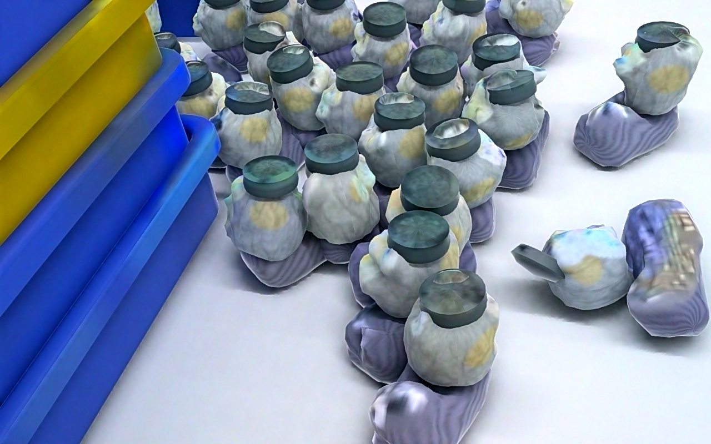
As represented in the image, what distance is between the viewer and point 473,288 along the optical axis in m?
0.291

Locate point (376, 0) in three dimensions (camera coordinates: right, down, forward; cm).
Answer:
(1.8, -18.8, 60.0)

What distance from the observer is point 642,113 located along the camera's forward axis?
0.412m

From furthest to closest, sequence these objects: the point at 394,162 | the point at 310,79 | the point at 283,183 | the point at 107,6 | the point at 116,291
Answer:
the point at 310,79 > the point at 394,162 > the point at 283,183 > the point at 116,291 > the point at 107,6

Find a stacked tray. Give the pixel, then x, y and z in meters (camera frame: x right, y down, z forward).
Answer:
[39, 261], at (-0.125, 0.016, 0.282)

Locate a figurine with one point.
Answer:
(340, 190)

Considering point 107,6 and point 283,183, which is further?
point 283,183

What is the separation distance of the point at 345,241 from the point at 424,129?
0.074 metres

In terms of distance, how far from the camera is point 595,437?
306 millimetres

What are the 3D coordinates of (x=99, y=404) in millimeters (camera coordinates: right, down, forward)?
(-125, 89, 345)

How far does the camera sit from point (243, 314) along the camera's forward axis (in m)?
0.380

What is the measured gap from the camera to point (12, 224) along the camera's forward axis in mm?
278

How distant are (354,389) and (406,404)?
55mm

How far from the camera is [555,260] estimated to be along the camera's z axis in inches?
13.12

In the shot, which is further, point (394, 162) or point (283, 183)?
point (394, 162)

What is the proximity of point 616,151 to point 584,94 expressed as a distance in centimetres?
7.9

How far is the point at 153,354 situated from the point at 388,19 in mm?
245

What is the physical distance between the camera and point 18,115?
261mm

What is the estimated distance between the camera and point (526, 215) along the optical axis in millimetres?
403
